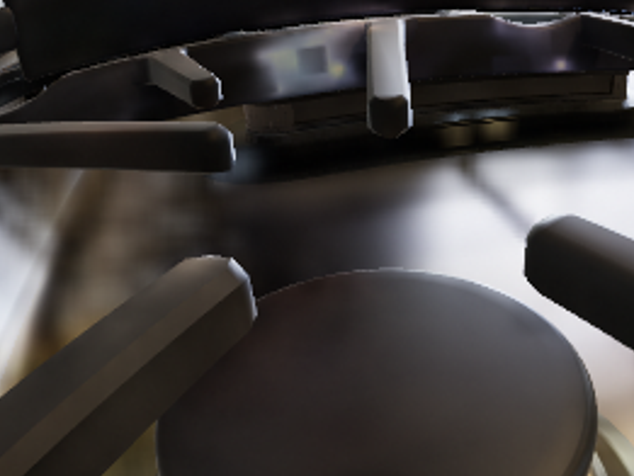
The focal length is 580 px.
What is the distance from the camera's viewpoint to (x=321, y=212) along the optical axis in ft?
0.750

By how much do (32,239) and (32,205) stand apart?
2.1 cm

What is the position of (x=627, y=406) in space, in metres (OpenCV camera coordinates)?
(0.072, 0.038, 0.116)

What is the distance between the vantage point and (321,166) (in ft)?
0.878

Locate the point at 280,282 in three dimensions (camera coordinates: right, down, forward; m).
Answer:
(-0.012, 0.014, 0.185)

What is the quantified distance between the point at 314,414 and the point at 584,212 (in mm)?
169

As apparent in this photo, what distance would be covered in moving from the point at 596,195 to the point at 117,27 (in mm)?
192

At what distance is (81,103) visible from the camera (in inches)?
6.67

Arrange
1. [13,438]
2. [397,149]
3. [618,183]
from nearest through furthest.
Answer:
1. [13,438]
2. [618,183]
3. [397,149]

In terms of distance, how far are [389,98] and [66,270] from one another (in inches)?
6.70

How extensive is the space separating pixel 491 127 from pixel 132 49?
0.178 metres

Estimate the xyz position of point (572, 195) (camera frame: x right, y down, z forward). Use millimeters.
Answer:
(103, -20, 220)

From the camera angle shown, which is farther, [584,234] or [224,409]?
[224,409]

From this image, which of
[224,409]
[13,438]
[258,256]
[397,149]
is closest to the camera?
[13,438]

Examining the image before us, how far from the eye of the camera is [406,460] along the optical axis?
0.216ft

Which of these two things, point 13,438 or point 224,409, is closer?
point 13,438

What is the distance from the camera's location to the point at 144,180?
0.295 metres

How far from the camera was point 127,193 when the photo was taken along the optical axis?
0.930ft

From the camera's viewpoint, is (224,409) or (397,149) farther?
(397,149)

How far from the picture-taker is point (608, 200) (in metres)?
0.213

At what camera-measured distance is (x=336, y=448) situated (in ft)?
0.227

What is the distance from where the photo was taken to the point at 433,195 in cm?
23.1

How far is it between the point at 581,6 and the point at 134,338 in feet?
0.714
